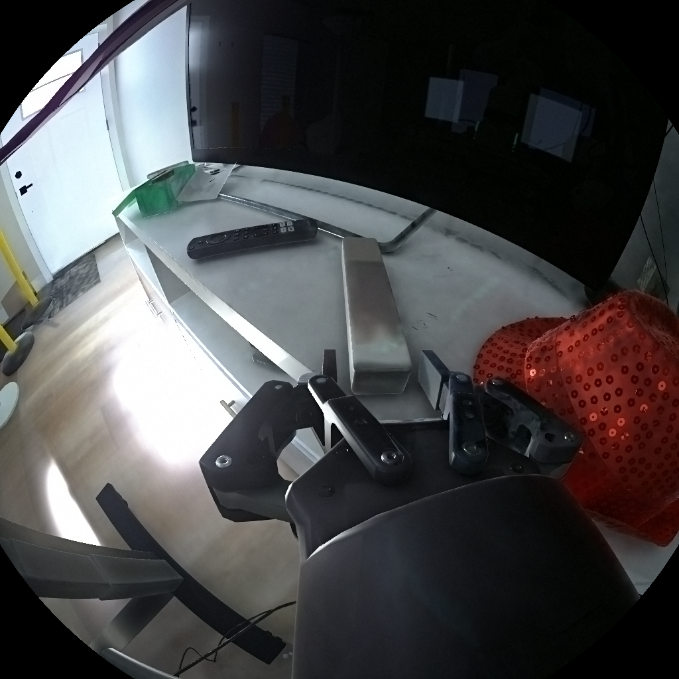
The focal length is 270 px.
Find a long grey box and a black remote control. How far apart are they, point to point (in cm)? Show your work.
Long grey box: at (380, 351), depth ≈ 15.7 cm
Black remote control: at (306, 233), depth ≈ 28.5 cm
Offset across the image ≈ 13.8 cm
Depth offset = 28.5 - 15.7 = 12.8 cm
Total distance = √(offset across the image² + depth offset²) = √(13.8² + 12.8²) = 18.8 cm
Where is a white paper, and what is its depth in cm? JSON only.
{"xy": [197, 184], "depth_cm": 46.5}
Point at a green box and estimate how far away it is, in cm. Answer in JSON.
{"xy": [158, 197], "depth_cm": 38.4}
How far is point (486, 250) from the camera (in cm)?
31.2
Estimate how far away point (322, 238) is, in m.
0.31
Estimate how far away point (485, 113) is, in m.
0.19
